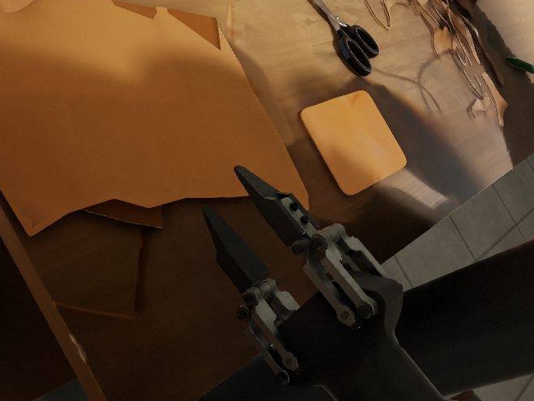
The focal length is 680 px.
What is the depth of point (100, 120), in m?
0.465
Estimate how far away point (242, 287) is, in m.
0.418
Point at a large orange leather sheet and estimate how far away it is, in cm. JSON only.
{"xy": [112, 151], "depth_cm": 46.4}
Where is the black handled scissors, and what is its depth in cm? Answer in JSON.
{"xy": [367, 48], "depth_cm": 74.4}
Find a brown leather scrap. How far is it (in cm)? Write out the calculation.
Location: (440, 39)
Edges: (435, 30), (447, 50)
Apparent size = sqrt((447 - 435)^2 + (50 - 30)^2) = 23 px
Physical size: about 3.1 cm
Depth = focal length * physical size / apparent size = 680 * 3.1 / 23 = 91.7 cm
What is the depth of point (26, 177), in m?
0.418
